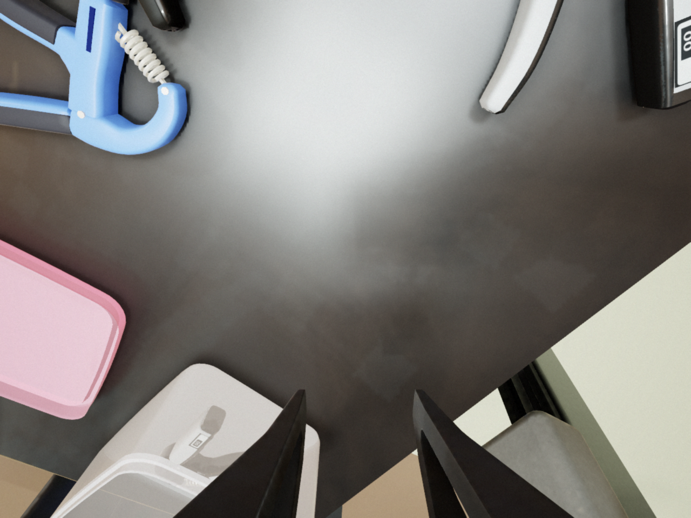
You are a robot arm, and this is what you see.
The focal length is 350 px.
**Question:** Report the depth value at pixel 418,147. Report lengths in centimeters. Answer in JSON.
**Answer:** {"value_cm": 22.7}

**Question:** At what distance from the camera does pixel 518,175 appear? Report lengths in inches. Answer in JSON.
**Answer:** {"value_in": 9.1}

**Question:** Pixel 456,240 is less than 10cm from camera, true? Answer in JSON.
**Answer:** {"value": false}

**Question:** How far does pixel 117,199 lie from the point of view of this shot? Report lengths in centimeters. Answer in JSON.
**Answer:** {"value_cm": 25.9}

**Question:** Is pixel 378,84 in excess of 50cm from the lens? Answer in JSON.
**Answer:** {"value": false}

